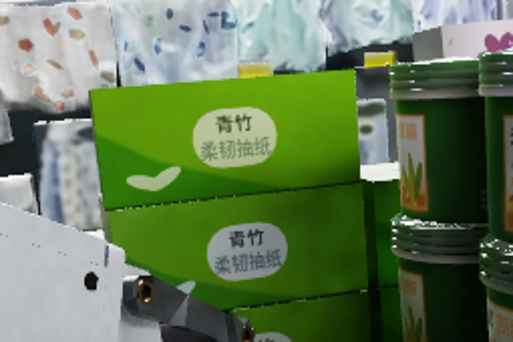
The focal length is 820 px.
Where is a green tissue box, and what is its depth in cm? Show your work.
Pixel: (294, 123)
Endpoints: (94, 150), (358, 128)
Size in the image = √((358 - 94)² + (150 - 128)²) = 265 px
True size ≈ 18.8 cm
Depth = focal length · true size / size in the image = 820 · 18.8 / 265 = 58.2 cm
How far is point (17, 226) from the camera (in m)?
0.155
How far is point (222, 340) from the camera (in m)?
0.227
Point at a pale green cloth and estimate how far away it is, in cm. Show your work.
Pixel: (264, 5)
Endpoints: (235, 18), (323, 14)
Size in the image = √((323 - 235)² + (18 - 14)²) = 88 px
True size ≈ 20.8 cm
Depth = focal length · true size / size in the image = 820 · 20.8 / 88 = 193.8 cm
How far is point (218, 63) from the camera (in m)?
1.908
